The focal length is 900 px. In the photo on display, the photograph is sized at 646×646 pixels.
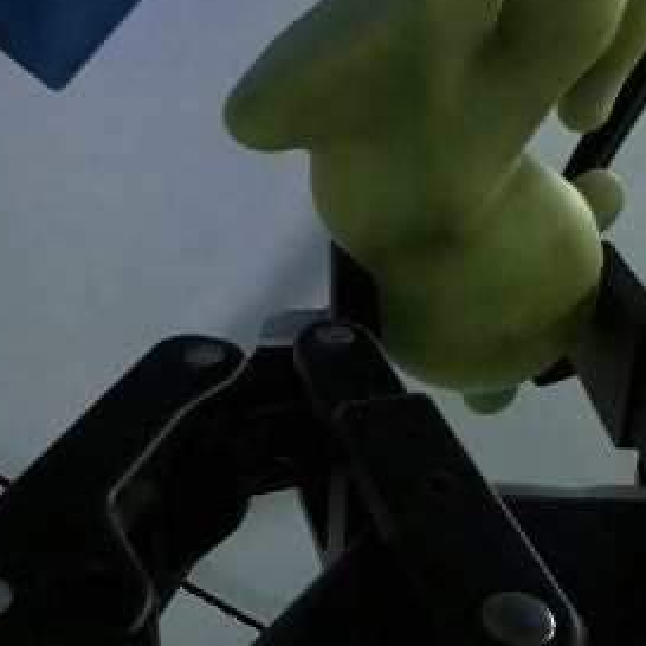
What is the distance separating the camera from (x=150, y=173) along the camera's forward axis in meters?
0.654

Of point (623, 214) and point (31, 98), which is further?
point (623, 214)

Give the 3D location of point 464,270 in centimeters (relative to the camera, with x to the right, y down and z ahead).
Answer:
(2.2, -0.8, 14.3)

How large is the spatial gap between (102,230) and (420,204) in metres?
0.534

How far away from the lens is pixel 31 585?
0.277ft

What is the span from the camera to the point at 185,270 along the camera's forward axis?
0.668 m

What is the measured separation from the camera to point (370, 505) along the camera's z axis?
0.316 feet

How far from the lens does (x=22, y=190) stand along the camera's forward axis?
2.006 feet

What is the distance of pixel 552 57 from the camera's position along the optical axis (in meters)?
0.129

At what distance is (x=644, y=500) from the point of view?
0.103 meters

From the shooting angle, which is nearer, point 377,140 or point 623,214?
point 377,140

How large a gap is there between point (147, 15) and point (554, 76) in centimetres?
57.6

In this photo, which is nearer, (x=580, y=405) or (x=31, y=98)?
(x=31, y=98)

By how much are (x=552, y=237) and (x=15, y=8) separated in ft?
0.289

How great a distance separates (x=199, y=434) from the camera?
120mm

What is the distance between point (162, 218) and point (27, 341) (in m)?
0.132

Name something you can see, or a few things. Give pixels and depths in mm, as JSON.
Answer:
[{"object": "yellow-green animal toy", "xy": [476, 249], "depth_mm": 143}]

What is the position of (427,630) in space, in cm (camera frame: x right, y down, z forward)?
(0.9, 2.7, 8.2)
